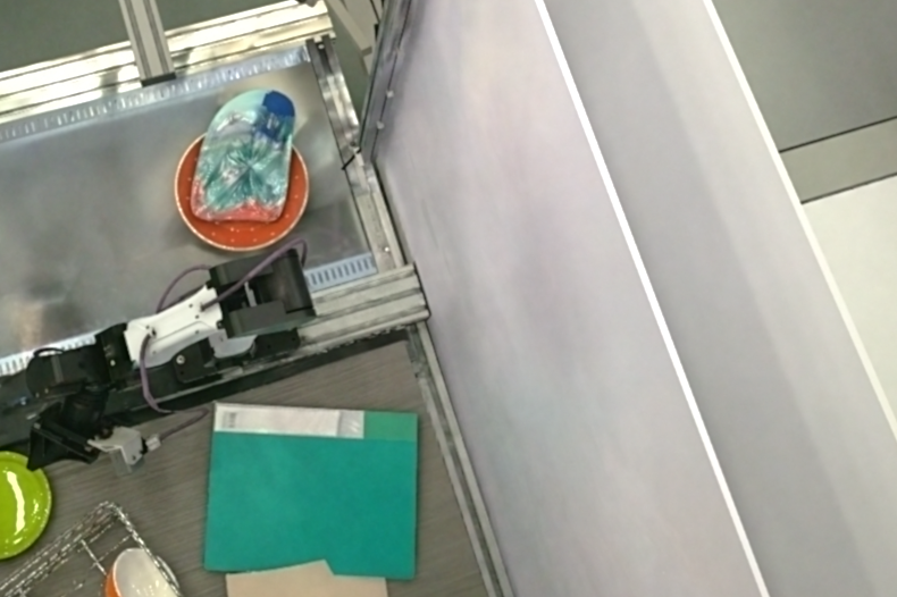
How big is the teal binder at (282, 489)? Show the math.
True size ≈ 31.5 cm
Edge pixels: (209, 486), (415, 496)
Size in pixels = √((415 - 209)² + (496 - 486)²) = 206 px
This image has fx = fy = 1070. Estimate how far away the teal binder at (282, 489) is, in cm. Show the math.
Depth = focal length × true size / size in pixels = 1070 × 31.5 / 206 = 163.6 cm
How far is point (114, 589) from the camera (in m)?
1.47
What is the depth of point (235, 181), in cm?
174.3
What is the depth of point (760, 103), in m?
1.87
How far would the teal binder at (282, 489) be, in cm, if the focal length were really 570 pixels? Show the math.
Depth = focal length × true size / size in pixels = 570 × 31.5 / 206 = 87.2 cm
